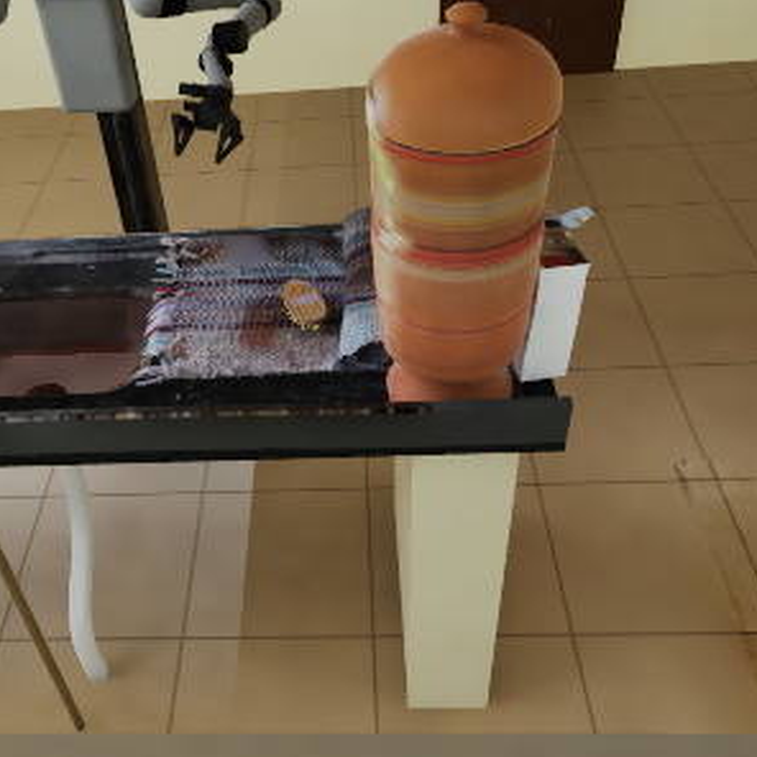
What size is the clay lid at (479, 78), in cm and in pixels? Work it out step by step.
Actual size ≈ 22.0 cm
Opposite edges: (370, 78), (562, 78)
Apparent size = 562 − 370 = 192 px
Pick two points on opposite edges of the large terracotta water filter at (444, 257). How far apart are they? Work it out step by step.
Actual size ≈ 21.5 cm
Opposite edges: (373, 256), (539, 259)
Apparent size = √((539 − 373)² + (259 − 256)²) = 166 px
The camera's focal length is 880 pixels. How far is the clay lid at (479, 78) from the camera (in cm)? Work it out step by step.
Depth = focal length × actual size / apparent size = 880 × 22.0 / 192 = 100.8 cm
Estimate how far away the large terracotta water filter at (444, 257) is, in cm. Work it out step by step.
Depth = focal length × actual size / apparent size = 880 × 21.5 / 166 = 114.0 cm
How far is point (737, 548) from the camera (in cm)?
206.6
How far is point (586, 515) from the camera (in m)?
2.176
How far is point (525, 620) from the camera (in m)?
1.975
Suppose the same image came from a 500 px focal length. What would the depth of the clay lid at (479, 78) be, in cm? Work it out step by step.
Depth = focal length × actual size / apparent size = 500 × 22.0 / 192 = 57.3 cm
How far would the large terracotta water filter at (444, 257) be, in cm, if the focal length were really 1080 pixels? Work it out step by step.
Depth = focal length × actual size / apparent size = 1080 × 21.5 / 166 = 139.9 cm
